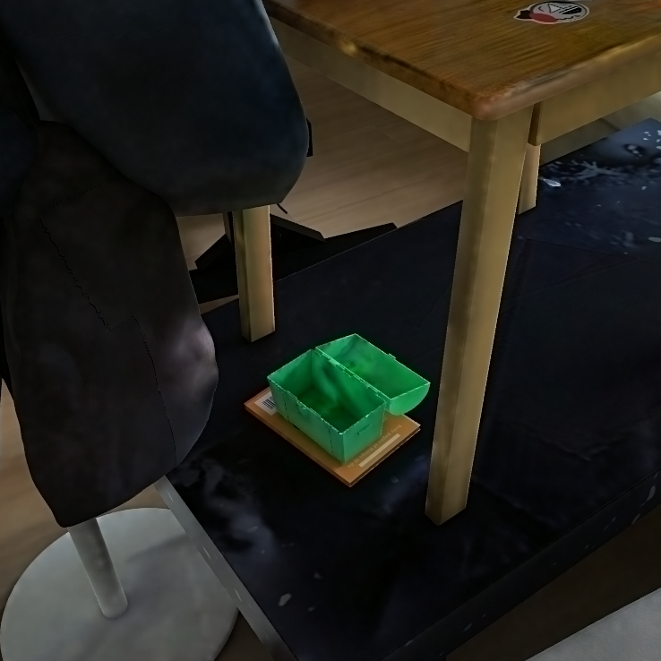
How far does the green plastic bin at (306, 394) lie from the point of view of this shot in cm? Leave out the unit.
111.1

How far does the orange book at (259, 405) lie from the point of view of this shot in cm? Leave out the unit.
110.4

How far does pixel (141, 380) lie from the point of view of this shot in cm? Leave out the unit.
85.6

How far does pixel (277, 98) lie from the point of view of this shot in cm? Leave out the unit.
70.0

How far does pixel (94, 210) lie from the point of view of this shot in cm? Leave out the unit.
77.3

